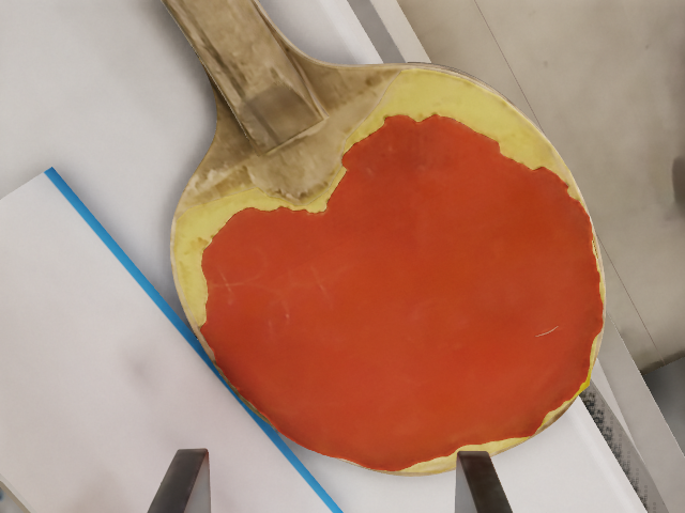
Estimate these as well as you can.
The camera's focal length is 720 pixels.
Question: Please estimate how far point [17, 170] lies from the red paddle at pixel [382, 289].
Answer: Roughly 143 mm.

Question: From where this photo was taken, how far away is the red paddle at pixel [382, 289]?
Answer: Around 261 mm.

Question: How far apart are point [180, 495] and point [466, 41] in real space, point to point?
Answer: Close to 1006 mm.

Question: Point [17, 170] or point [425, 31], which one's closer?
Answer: Pretty sure it's point [17, 170].

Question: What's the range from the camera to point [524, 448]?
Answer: Point [524, 448] sits about 299 mm away.

